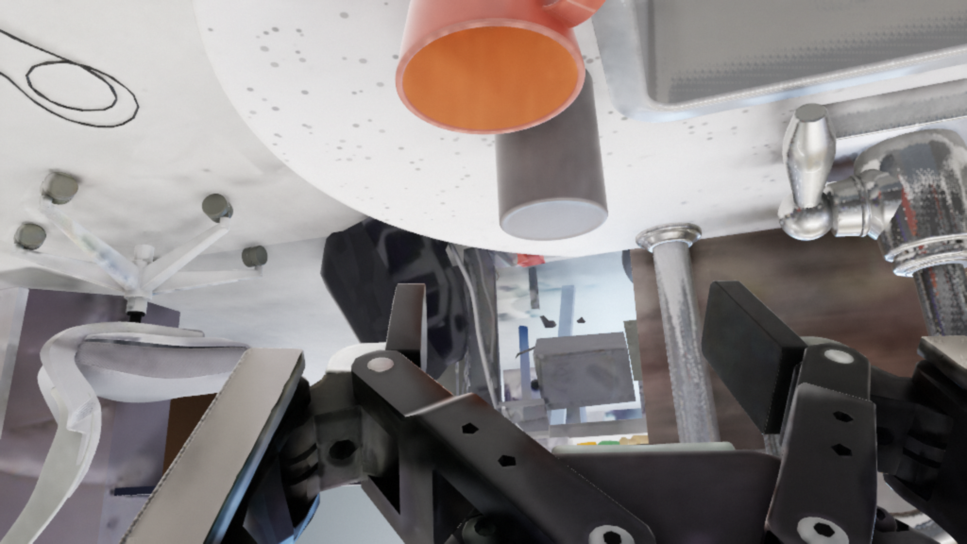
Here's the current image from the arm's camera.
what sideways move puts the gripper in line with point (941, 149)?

right 0.182 meters

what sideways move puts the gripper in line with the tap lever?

right 0.123 meters

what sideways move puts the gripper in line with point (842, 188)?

right 0.151 meters

